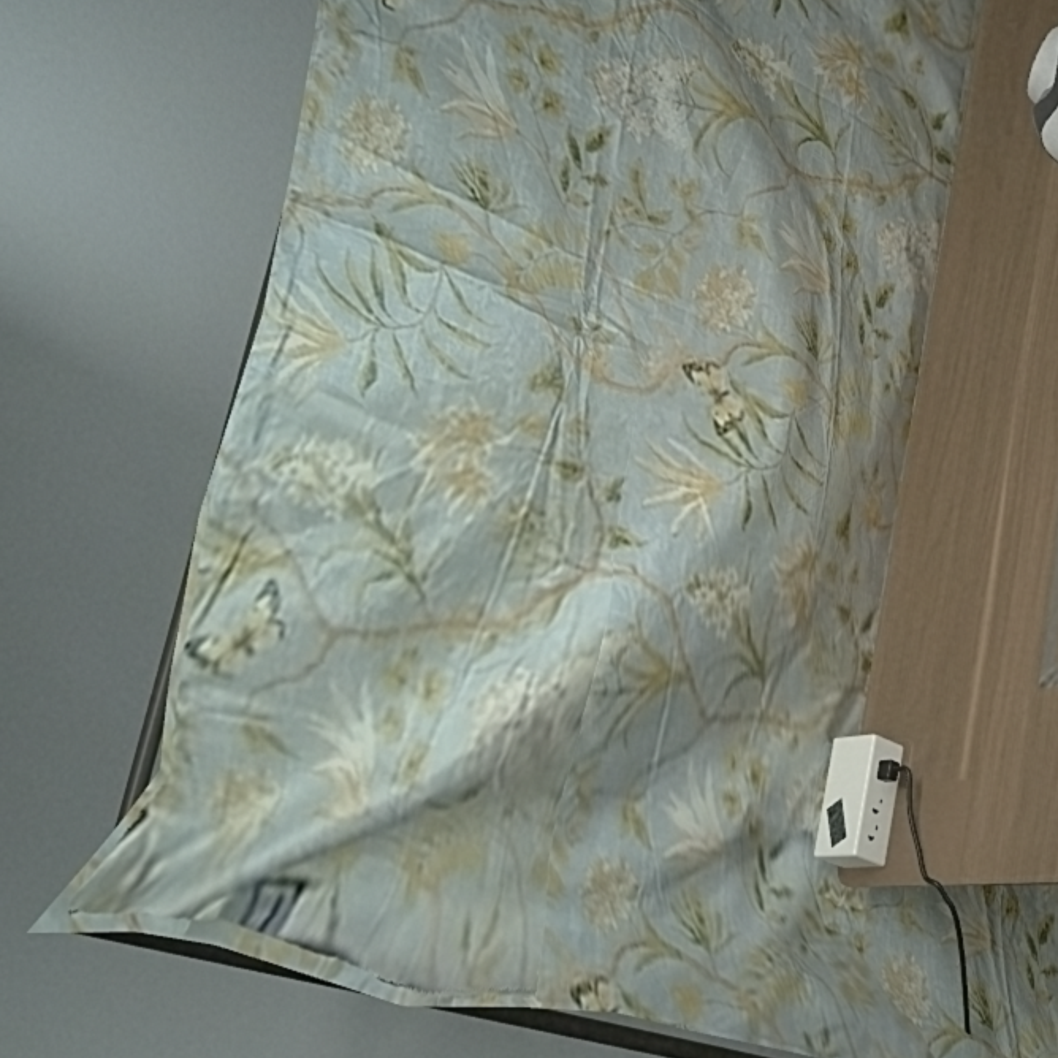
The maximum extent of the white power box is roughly 0.15 meters.
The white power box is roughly 0.08 meters across.
